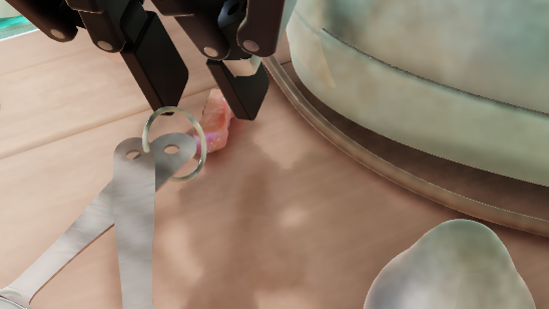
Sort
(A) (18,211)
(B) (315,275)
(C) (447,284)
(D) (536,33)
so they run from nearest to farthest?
(C) (447,284) → (D) (536,33) → (B) (315,275) → (A) (18,211)

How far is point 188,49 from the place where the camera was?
0.42m

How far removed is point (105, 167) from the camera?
1.178ft

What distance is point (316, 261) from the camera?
320 mm

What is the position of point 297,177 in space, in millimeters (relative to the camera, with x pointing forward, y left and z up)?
(353, -9, -9)

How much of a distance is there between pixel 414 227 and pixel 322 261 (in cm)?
3.9

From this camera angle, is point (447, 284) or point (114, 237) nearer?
point (447, 284)

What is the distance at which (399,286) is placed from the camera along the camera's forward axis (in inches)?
9.79

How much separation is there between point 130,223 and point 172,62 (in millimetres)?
97

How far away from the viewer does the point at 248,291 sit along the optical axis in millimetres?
310

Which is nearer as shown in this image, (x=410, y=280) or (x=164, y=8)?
(x=410, y=280)

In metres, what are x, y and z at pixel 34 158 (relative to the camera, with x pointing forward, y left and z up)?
(0.364, 0.096, -0.001)

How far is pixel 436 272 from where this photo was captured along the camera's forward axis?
0.778 ft

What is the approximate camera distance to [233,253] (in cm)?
32.4

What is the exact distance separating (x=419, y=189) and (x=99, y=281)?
0.403ft

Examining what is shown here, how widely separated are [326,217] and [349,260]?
0.075 feet

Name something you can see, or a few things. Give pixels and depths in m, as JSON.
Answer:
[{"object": "metal measuring cup", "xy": [140, 226], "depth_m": 0.285}]

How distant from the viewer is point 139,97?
391 mm
